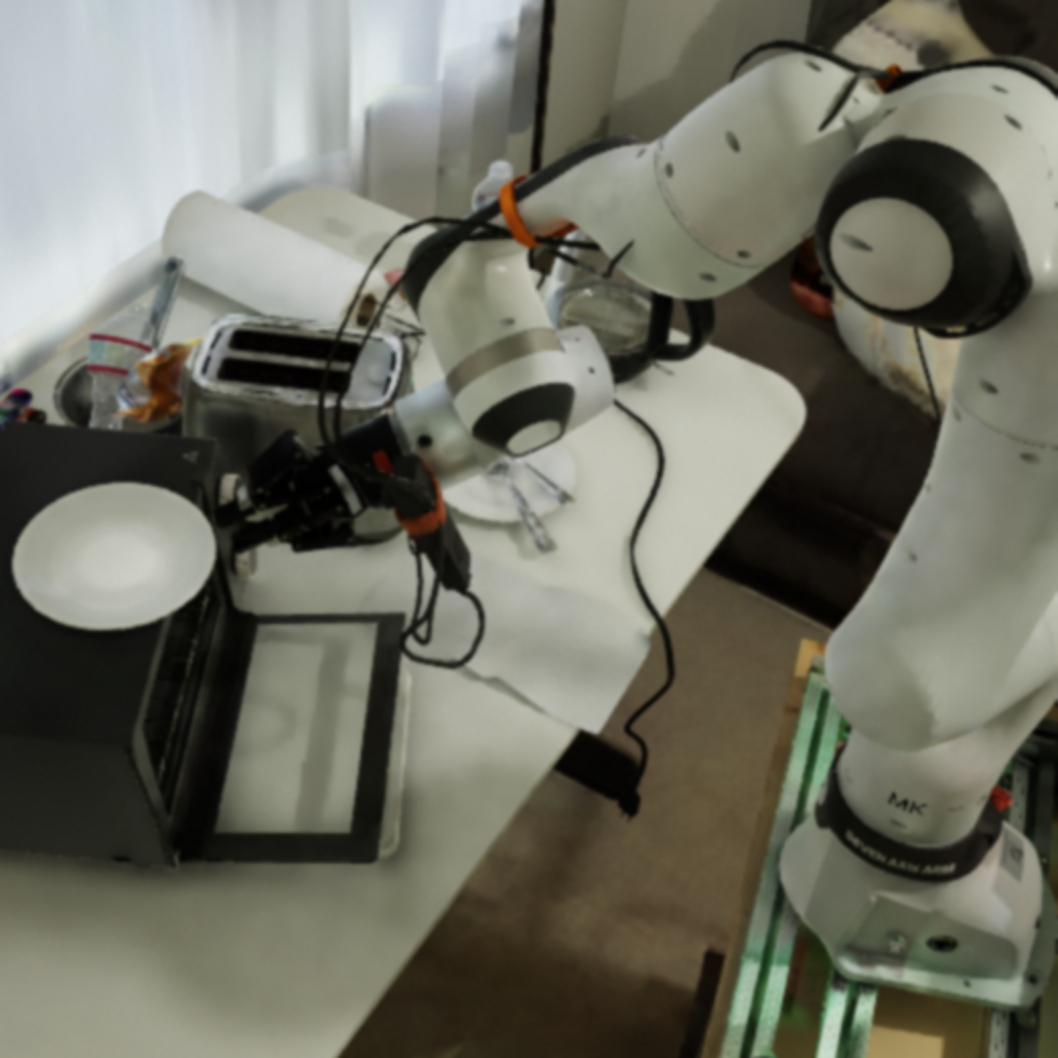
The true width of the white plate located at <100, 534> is 0.17 m.
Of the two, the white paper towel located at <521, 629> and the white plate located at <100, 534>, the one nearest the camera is the white plate.
